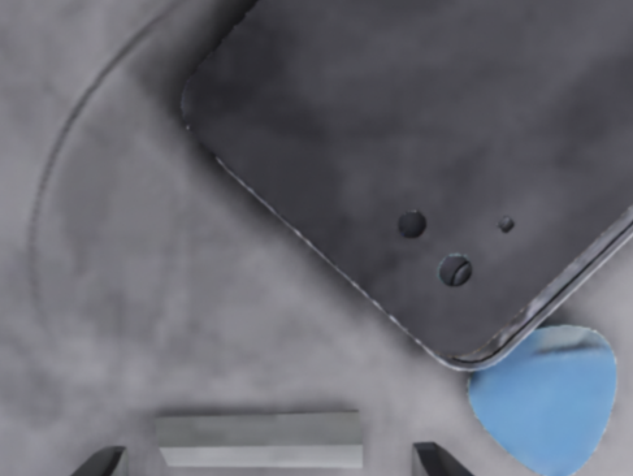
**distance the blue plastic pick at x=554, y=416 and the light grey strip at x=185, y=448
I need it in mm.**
77

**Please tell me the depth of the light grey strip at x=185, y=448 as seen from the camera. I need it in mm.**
197

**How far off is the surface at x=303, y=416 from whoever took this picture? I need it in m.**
0.201

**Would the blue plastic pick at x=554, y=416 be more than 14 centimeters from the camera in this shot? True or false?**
True

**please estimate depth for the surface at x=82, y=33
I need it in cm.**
17.9

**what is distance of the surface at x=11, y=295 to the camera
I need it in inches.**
7.5

